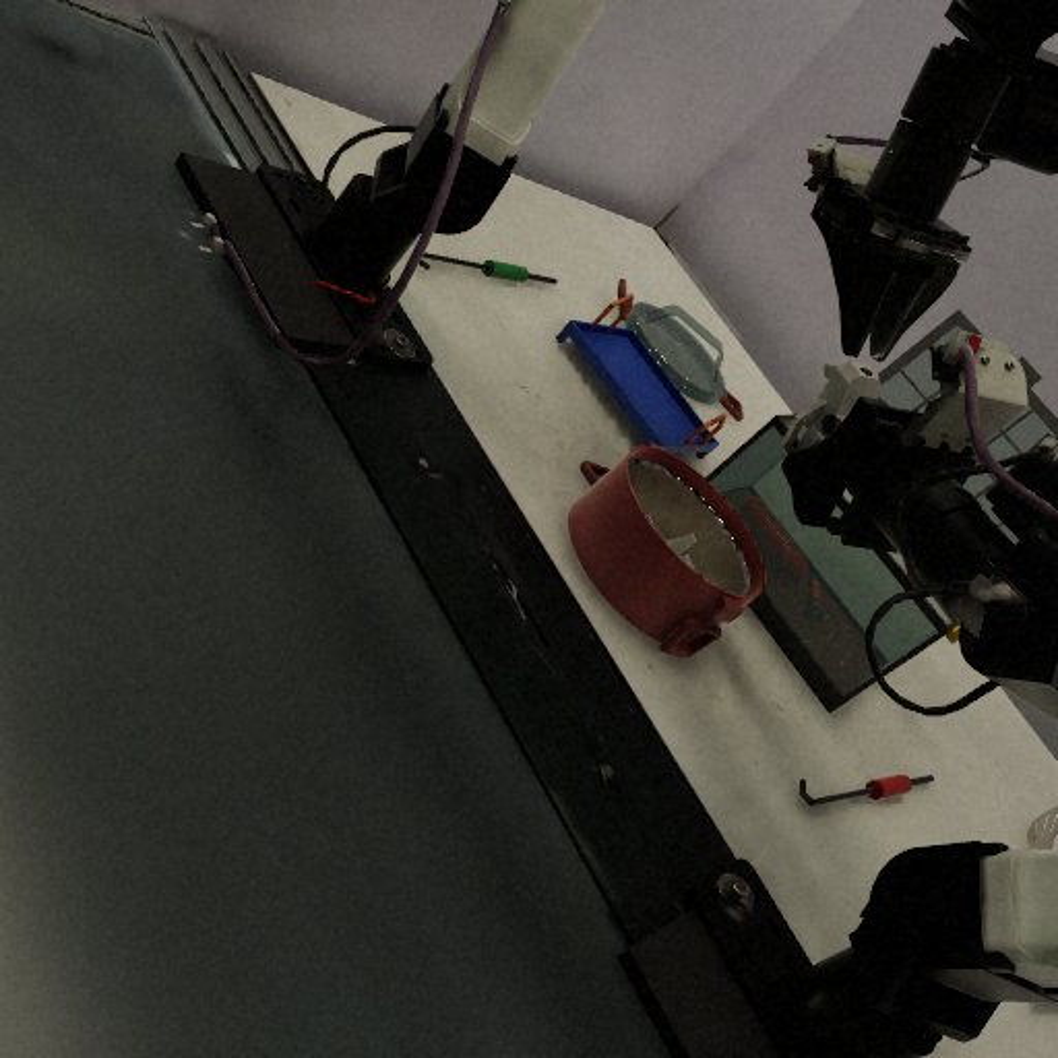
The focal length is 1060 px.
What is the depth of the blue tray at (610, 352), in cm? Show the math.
Real size ≈ 17.6 cm
Edges: (595, 318), (712, 452)
Size in pixels = √((712 − 595)² + (452 − 318)²) = 178 px
Depth = focal length × real size ÷ size in pixels = 1060 × 17.6 ÷ 178 = 104.8 cm
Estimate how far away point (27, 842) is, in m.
0.40
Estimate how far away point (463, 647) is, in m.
0.64
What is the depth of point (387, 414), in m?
0.74
